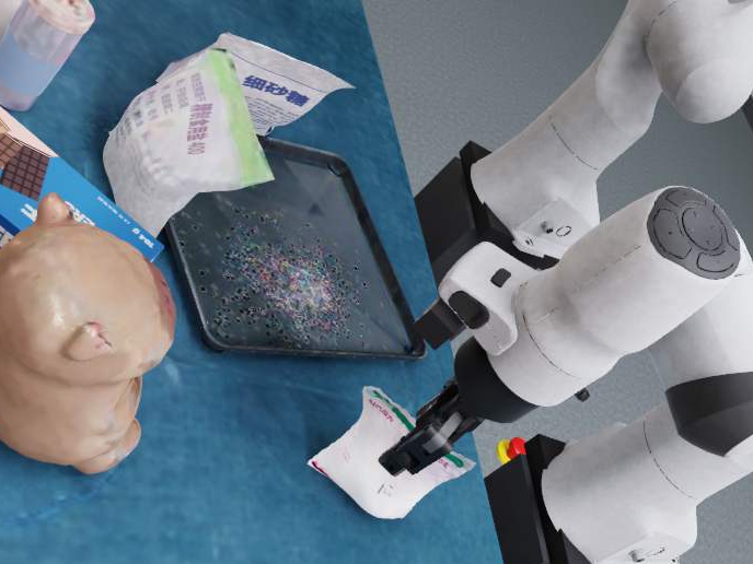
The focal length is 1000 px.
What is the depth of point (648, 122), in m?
1.291
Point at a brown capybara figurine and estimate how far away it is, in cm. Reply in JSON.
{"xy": [36, 371], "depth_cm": 63.0}
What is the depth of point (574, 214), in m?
1.374
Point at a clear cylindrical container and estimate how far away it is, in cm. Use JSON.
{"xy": [27, 78], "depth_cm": 86.5}
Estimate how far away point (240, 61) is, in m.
0.969
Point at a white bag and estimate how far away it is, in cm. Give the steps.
Position in the image: (159, 129)
Endpoints: (109, 179), (248, 110)
Size in the image = √((248 − 109)² + (179 − 110)²) = 155 px
Actual size ≈ 14.8 cm
Distance = focal length × actual size ÷ size in the image = 1000 × 14.8 ÷ 155 = 95.5 cm
